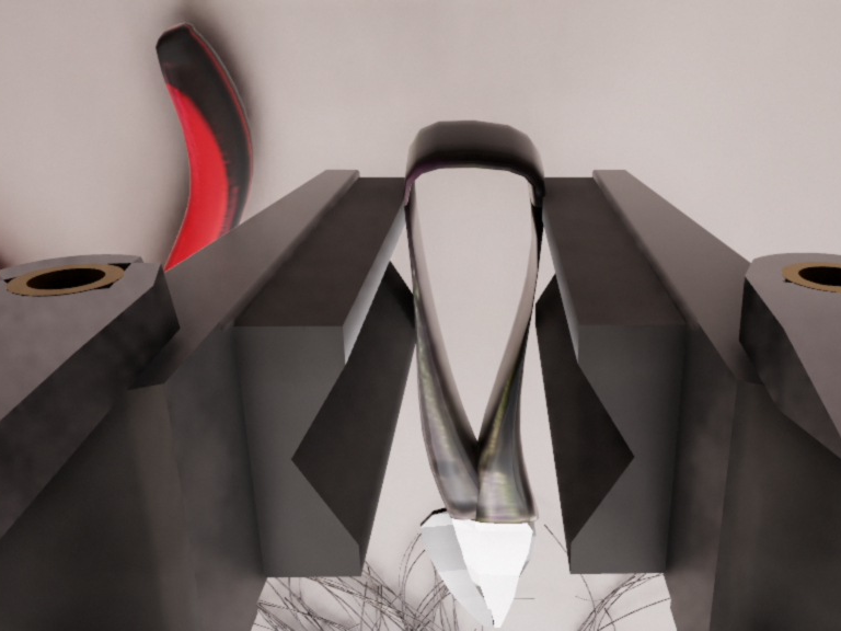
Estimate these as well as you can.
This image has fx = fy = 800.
[request] What's the distance between the gripper's fingertips and the red handled pliers seen at (177,47)?
[reply] approximately 2.8 inches
